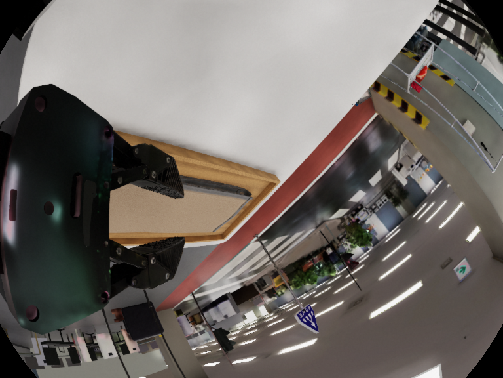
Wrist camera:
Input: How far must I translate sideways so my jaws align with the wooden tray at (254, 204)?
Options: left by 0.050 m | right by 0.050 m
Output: right by 0.050 m
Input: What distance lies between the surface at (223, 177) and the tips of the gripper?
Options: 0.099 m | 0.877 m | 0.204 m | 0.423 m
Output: 0.204 m
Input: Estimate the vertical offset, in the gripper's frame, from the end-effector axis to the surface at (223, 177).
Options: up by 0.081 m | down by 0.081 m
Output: up by 0.081 m
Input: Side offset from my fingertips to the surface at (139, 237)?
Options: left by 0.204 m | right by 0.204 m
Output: left by 0.204 m
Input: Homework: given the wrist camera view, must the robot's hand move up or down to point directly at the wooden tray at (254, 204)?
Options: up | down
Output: up
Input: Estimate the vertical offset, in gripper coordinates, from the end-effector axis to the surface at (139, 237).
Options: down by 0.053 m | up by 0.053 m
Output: down by 0.053 m
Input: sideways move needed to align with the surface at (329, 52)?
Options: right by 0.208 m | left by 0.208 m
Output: right by 0.208 m
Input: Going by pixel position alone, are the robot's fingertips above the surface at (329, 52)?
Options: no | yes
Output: no
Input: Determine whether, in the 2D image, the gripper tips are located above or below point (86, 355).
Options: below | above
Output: above
